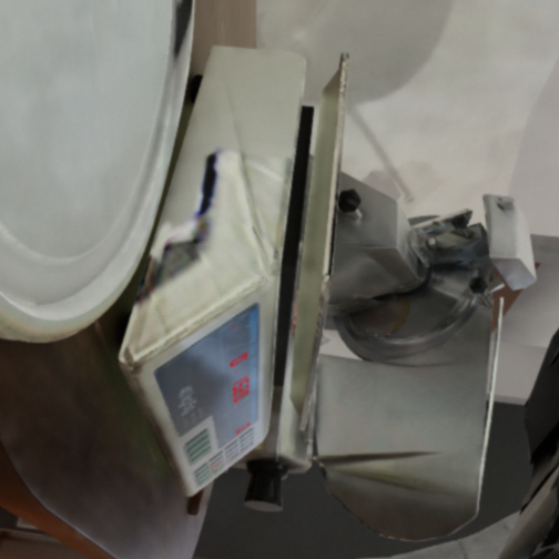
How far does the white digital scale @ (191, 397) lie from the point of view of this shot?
41.9 centimeters
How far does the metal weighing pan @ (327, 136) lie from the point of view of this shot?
46.2 centimeters
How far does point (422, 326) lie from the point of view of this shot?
92.7 centimeters
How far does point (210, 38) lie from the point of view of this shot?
55.9 centimeters
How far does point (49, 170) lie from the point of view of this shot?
23.0 centimeters
